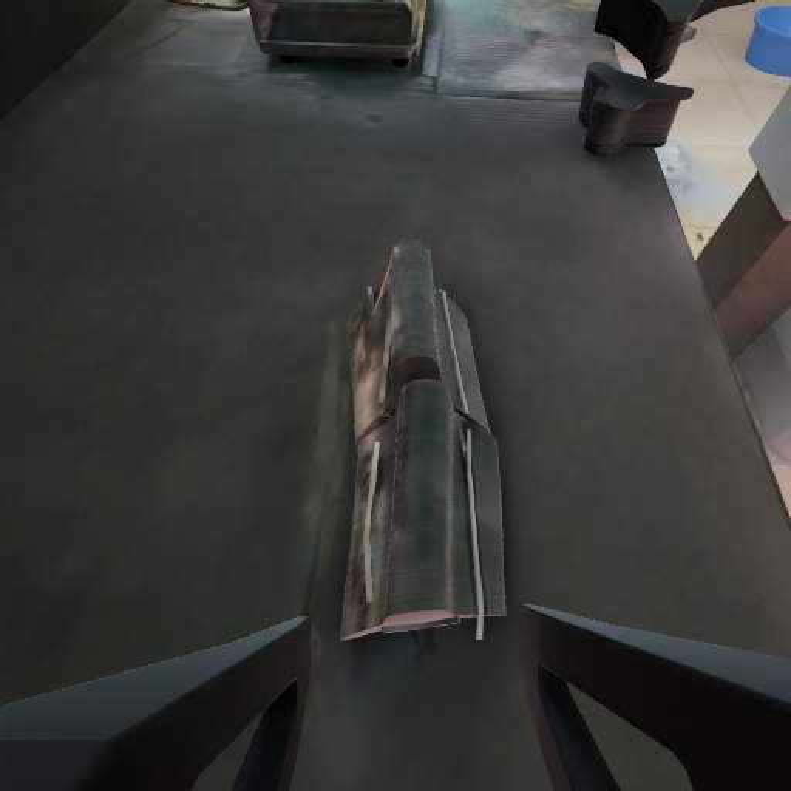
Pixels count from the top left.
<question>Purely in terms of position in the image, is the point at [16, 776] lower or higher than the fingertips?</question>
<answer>The point at [16, 776] is lower in the image.</answer>
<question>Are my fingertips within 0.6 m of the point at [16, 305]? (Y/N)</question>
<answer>Y.</answer>
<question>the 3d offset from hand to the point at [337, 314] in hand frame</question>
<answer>The point at [337, 314] is 0.043 m left, 0.100 m up and 0.203 m forward.</answer>
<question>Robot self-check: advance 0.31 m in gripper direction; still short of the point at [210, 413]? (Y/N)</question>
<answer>N.</answer>
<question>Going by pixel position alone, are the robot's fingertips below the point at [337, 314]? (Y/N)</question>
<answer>Y.</answer>
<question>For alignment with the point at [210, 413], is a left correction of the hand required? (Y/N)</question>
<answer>Y.</answer>
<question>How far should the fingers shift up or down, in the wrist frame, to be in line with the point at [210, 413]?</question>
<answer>Target offset 0.038 m up.</answer>
